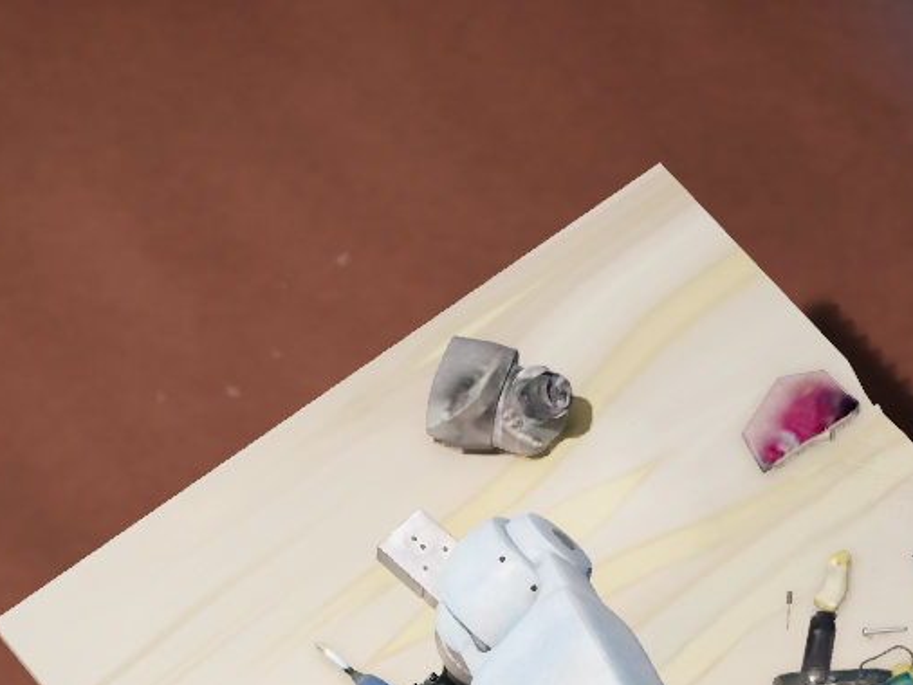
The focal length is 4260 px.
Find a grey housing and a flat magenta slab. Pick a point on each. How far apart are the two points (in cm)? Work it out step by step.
Grey housing: at (461, 406), depth ≈ 311.6 cm
Flat magenta slab: at (773, 431), depth ≈ 313.7 cm
Difference in the image plane ≈ 23.1 cm
Depth difference = 313.7 − 311.6 = 2.1 cm
Distance = √(difference in the image plane² + depth difference²) = √(23.1² + 2.1²) = 23.2 cm
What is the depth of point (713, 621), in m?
3.084
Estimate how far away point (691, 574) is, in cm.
310.4
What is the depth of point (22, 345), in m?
3.854
